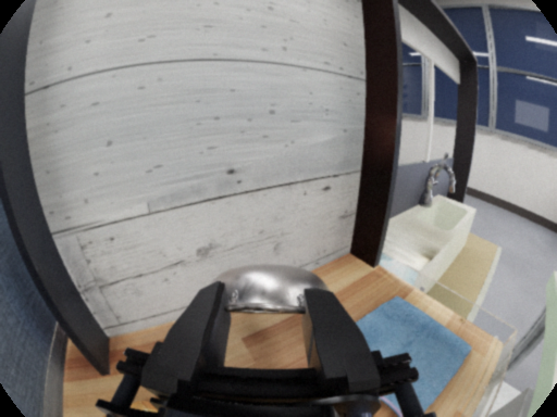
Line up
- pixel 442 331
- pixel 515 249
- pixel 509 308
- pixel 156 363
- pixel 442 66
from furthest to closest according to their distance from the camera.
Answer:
pixel 515 249 > pixel 509 308 > pixel 442 66 > pixel 442 331 > pixel 156 363

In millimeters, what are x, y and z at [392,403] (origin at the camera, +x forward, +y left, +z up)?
(105, -82, -141)

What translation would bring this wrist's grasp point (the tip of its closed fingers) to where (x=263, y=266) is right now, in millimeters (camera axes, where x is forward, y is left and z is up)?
(32, 4, 10)

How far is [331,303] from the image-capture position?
0.258 feet

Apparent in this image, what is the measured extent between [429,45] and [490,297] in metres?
1.14

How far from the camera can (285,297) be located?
0.352 feet

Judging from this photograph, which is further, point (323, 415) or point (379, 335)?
point (379, 335)

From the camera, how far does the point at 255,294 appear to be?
10.7 cm

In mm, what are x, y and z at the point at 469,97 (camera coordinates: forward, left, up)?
(388, -496, 290)

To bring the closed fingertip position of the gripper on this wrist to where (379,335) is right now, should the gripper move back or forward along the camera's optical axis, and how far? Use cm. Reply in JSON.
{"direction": "forward", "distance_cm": 7.3}

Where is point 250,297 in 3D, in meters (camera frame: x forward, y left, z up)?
(0.106, 0.014, -0.044)

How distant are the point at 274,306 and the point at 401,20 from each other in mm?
408

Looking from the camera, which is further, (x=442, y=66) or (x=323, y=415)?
(x=442, y=66)

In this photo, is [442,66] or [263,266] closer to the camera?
[263,266]

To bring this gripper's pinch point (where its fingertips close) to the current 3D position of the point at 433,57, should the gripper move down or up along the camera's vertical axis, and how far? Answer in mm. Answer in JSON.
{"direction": "up", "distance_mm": 338}

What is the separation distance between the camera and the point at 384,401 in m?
0.11

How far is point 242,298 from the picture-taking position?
4.20 inches

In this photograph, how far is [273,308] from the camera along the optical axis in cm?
7.6

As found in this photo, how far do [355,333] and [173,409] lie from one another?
0.187 feet

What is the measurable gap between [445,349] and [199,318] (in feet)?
0.69

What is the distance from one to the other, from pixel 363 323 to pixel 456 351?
0.325 feet

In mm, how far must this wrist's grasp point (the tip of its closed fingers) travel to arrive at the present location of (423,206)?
429

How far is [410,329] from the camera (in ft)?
0.55

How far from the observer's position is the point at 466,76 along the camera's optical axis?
1.226 ft

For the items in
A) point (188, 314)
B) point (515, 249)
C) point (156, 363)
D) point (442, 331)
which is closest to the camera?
point (156, 363)

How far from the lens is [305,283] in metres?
0.12
